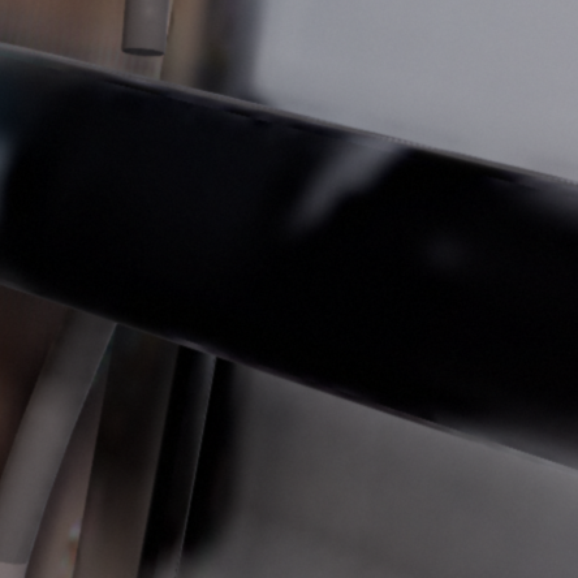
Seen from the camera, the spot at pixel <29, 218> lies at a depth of 0.343 metres.
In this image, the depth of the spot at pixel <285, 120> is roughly 0.317 metres.
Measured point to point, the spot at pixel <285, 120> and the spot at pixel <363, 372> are 0.035 metres apart.
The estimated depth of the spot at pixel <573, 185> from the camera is 0.292 metres.
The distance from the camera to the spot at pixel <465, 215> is 0.294 metres.
